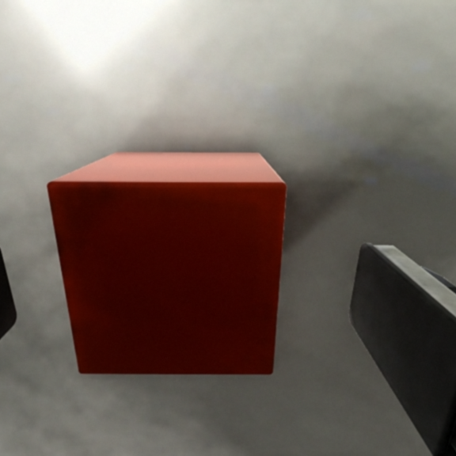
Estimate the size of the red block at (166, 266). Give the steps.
Real size ≈ 6.0 cm
Edges: (166, 152), (166, 374)
Size in pixels = 374 − 152 = 222 px
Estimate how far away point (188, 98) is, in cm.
10.9
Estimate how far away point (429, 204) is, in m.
0.121
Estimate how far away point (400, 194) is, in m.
0.119
